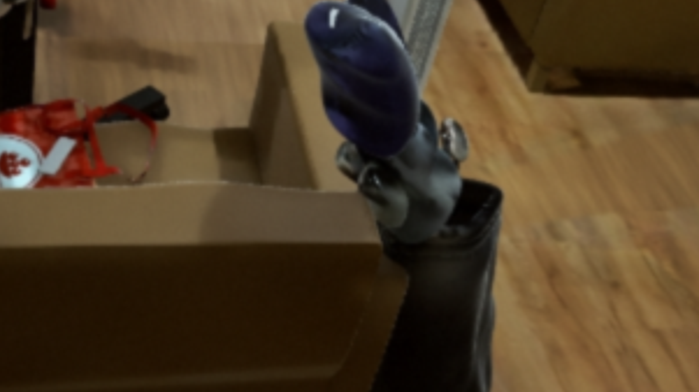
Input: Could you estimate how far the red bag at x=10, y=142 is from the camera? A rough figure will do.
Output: 2.0 meters.
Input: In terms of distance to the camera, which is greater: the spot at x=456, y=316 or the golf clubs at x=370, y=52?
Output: The spot at x=456, y=316.
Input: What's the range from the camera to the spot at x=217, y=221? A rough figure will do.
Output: 1.4 meters.
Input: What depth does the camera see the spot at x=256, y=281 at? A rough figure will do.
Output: 1.5 meters.
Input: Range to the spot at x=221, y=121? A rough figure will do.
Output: 2.9 meters.
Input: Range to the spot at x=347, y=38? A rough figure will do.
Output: 1.4 meters.
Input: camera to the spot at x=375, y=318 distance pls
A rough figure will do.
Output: 1.7 meters.
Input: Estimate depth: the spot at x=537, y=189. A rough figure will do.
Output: 3.0 meters.
